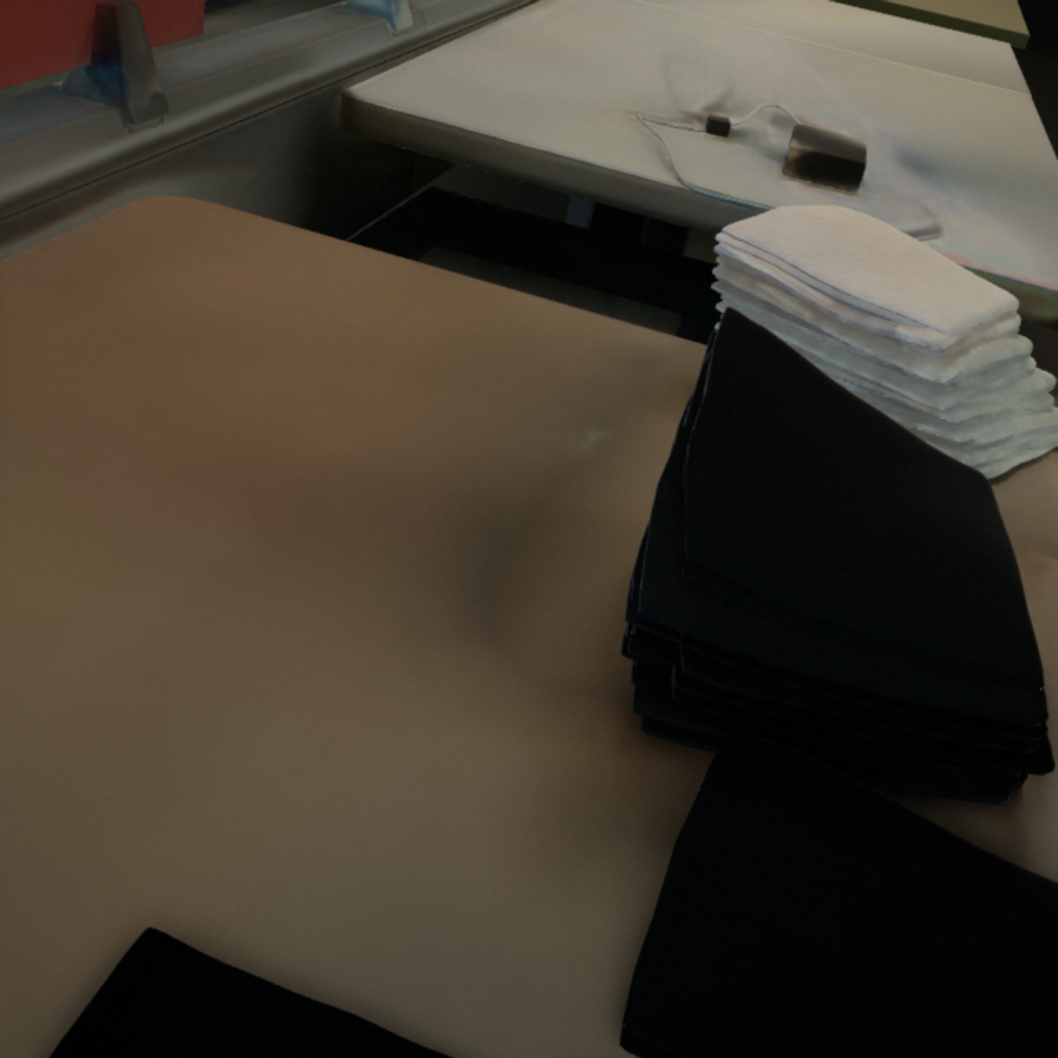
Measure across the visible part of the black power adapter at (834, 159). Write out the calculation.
True size ~ 7.9 cm
Edge pixels: (788, 148), (865, 168)
Apparent size = sqrt((865 - 788)**2 + (168 - 148)**2) = 80 px
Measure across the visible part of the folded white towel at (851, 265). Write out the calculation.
True size ~ 16.5 cm
Edge pixels: (758, 214), (975, 333)
Apparent size = sqrt((975 - 758)**2 + (333 - 214)**2) = 247 px
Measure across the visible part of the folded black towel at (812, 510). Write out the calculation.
True size ~ 16.5 cm
Edge pixels: (669, 456), (1023, 590)
Apparent size = sqrt((1023 - 669)**2 + (590 - 456)**2) = 379 px
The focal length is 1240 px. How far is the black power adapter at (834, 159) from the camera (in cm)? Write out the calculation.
Depth = focal length * true size / apparent size = 1240 * 7.9 / 80 = 122.5 cm
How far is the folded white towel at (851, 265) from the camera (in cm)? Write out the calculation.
Depth = focal length * true size / apparent size = 1240 * 16.5 / 247 = 82.8 cm
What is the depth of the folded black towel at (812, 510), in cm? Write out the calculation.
Depth = focal length * true size / apparent size = 1240 * 16.5 / 379 = 54.0 cm
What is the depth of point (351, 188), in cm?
137.8
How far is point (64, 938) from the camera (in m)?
0.387
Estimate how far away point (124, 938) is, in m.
0.391
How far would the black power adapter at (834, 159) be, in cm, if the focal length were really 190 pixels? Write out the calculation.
Depth = focal length * true size / apparent size = 190 * 7.9 / 80 = 18.8 cm
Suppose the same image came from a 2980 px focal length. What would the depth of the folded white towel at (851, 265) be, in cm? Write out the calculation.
Depth = focal length * true size / apparent size = 2980 * 16.5 / 247 = 199.1 cm
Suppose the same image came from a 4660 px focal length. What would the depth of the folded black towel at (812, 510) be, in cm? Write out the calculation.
Depth = focal length * true size / apparent size = 4660 * 16.5 / 379 = 202.9 cm
